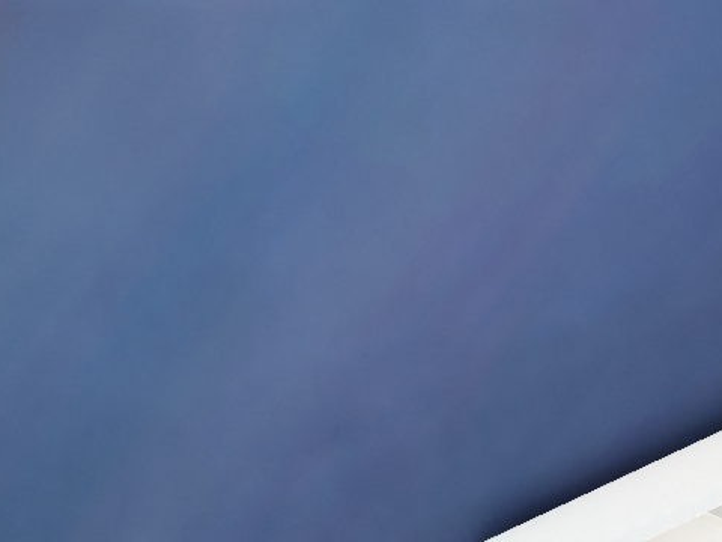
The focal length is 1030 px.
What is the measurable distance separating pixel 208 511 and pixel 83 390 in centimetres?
2.2

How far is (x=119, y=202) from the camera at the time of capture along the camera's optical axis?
0.436 ft

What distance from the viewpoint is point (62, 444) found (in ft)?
0.430

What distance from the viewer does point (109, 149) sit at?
13.3 cm

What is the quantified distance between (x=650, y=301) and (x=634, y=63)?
32 millimetres

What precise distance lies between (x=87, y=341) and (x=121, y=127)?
0.028m

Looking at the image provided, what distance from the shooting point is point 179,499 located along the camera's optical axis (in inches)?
5.17

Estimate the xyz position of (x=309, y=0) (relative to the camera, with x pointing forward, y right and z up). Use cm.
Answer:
(13.6, -0.7, 3.5)

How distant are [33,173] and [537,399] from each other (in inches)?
2.80

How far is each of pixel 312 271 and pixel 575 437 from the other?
1.59 inches

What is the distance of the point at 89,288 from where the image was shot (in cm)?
13.2

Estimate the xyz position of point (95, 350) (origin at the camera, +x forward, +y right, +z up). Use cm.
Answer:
(13.2, -3.4, -1.0)

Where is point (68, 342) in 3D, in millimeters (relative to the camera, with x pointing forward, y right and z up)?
(132, -37, -9)

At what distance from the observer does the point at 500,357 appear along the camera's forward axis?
0.134 metres

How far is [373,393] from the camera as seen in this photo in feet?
0.436

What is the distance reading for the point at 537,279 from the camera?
0.135 metres

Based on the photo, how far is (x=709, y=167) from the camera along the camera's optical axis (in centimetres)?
13.6
